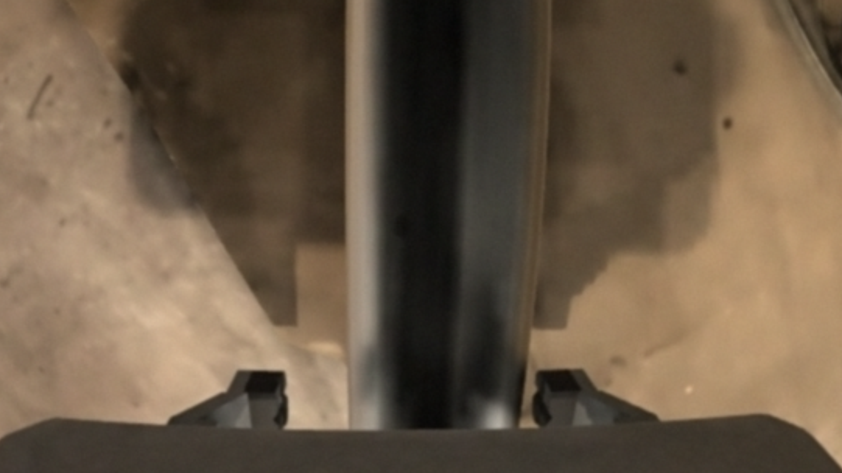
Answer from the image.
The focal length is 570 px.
planar TCP move to pixel (x=635, y=123) - Right by 3 inches; up by 3 inches.
gap fingertips pixel (x=279, y=170) - 3 inches.
depth of pixel (x=635, y=123) - 7 inches.
